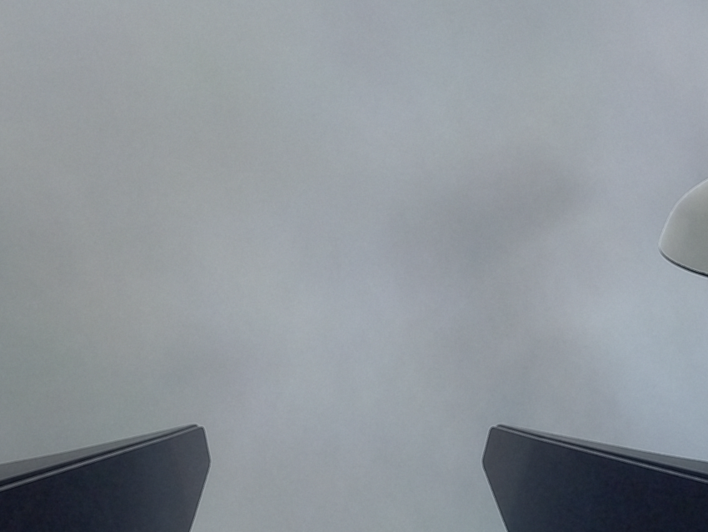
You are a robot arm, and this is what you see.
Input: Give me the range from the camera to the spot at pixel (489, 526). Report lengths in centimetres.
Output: 21.9
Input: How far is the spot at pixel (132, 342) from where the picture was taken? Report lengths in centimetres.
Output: 13.7
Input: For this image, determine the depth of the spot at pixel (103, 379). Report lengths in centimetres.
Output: 13.1
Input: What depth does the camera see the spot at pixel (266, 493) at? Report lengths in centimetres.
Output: 15.6
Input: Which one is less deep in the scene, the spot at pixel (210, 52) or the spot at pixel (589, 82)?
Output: spot at pixel (210, 52)
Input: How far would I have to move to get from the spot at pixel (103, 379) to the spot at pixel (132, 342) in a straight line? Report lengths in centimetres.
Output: 1.5
